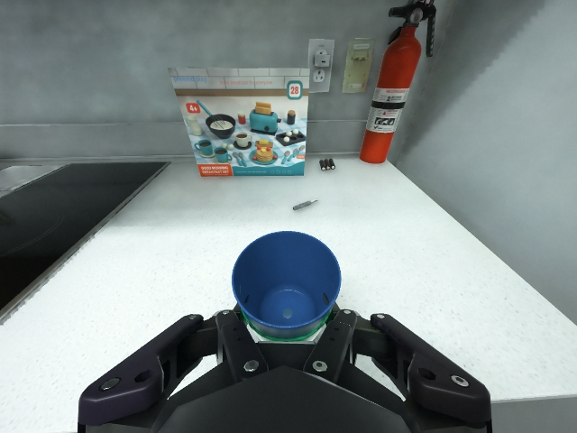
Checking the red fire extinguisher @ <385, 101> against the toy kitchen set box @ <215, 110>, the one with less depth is the toy kitchen set box.
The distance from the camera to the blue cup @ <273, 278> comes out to 18.8 cm.
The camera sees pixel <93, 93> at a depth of 52.4 cm.
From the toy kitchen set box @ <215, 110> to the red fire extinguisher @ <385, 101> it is 42.0 cm.
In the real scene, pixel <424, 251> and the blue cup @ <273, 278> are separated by 27.2 cm, point to point.
